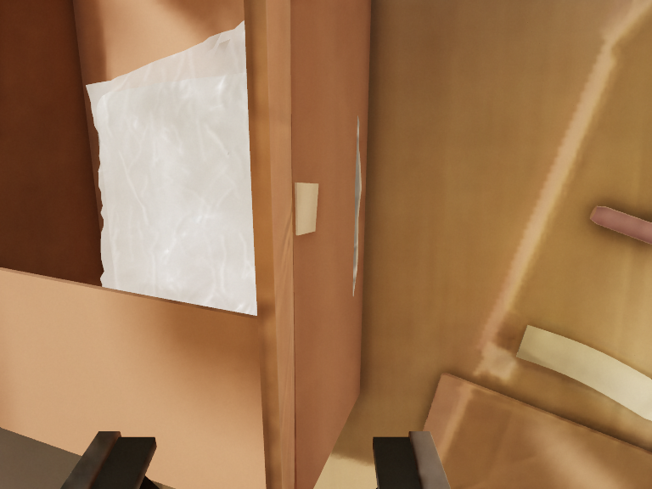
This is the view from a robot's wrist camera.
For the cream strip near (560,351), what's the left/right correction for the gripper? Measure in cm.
Maybe 13.3 centimetres to the right.

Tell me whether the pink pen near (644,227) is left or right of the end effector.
Right.

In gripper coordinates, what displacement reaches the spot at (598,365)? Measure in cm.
The TCP reaches the spot at (598,365) after a tool-frame translation of 15.0 centimetres to the right, 6.3 centimetres down and 11.3 centimetres forward.

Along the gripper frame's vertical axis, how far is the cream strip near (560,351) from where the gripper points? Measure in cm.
The up/down move of the end effector in its own frame that lines it up with the cream strip near (560,351) is 5.9 centimetres down.

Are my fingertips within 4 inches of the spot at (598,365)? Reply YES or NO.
NO

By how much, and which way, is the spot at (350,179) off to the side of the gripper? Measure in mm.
Roughly 24 millimetres to the right for the spot at (350,179).

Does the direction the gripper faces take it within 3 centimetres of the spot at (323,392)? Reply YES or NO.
NO

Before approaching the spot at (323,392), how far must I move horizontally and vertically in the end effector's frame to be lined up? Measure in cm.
To center the spot at (323,392) on the tool axis, the gripper moves 1.2 centimetres to the right and 6.2 centimetres down.

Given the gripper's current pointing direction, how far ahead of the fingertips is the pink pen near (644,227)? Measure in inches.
Still 4.6 inches.

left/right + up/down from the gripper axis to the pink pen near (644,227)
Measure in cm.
The in-plane displacement from the gripper axis to the pink pen near (644,227) amounts to 15.4 centimetres to the right and 1.0 centimetres up.

